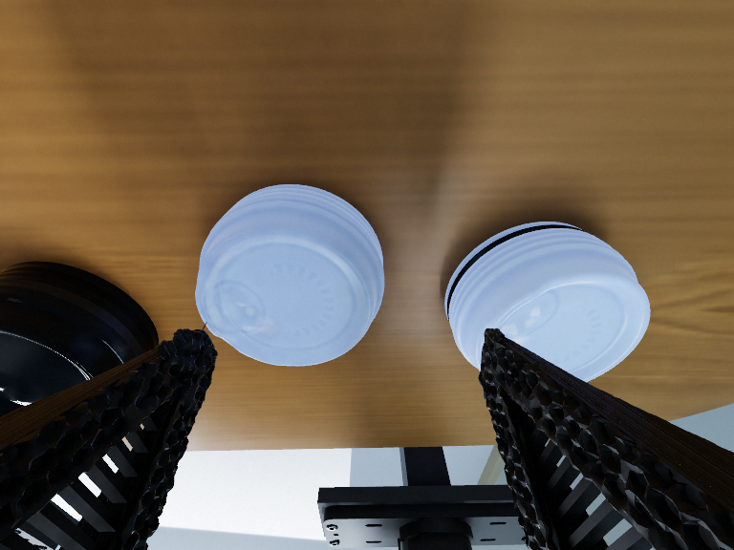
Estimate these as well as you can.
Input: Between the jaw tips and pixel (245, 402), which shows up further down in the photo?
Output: Pixel (245, 402).
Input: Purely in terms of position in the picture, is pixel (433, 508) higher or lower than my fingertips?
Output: Lower.
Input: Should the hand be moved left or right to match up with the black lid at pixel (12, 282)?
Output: Left.
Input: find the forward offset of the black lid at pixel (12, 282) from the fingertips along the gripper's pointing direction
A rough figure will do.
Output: 4 centimetres.
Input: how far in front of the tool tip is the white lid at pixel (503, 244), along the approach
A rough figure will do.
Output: 4 centimetres.
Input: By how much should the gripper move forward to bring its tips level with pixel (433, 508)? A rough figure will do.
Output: 4 centimetres.
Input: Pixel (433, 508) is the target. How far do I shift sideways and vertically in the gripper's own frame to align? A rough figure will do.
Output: Right 7 centimetres, down 24 centimetres.
